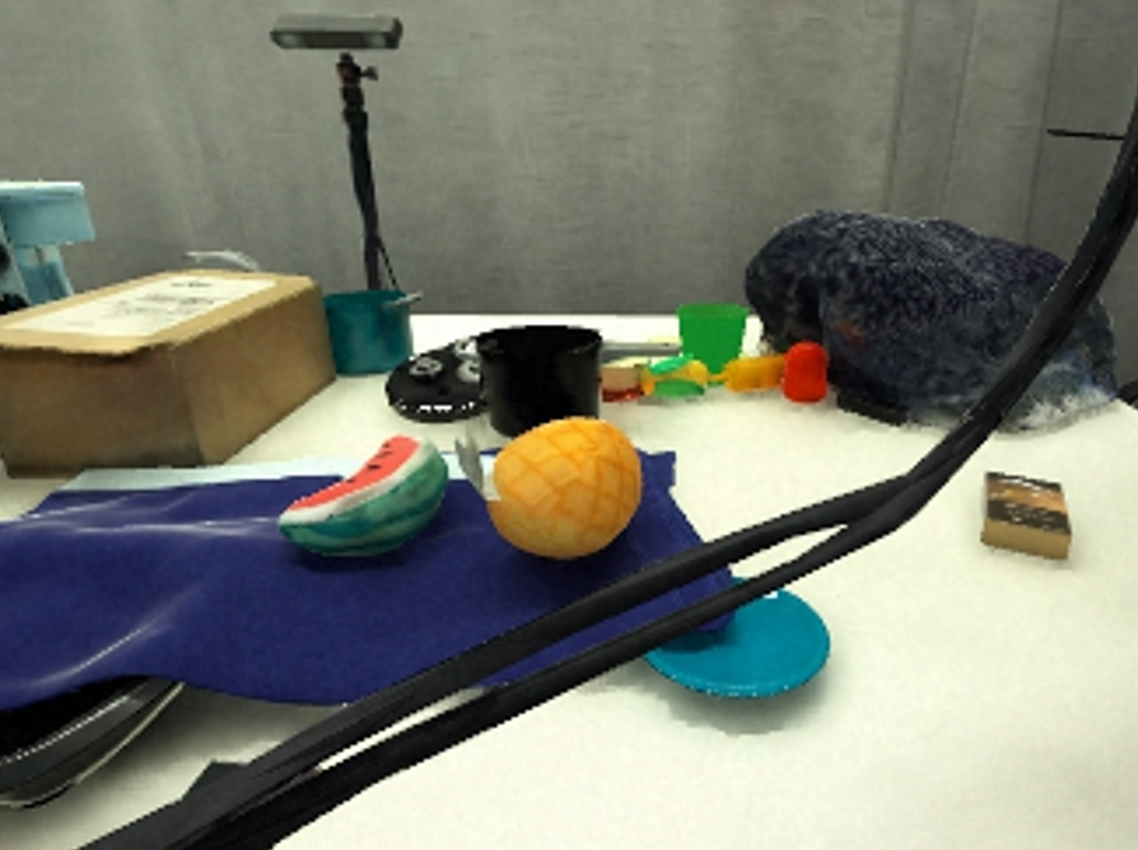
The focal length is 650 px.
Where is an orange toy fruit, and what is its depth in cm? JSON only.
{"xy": [593, 487], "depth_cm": 35.4}
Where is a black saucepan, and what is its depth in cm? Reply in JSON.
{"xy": [558, 383], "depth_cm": 54.9}
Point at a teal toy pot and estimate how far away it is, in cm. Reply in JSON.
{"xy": [383, 330], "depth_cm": 73.1}
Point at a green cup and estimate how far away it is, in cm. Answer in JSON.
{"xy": [719, 334], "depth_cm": 67.5}
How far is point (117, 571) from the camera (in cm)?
34.3
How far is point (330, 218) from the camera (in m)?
1.207
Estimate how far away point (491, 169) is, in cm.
116.9
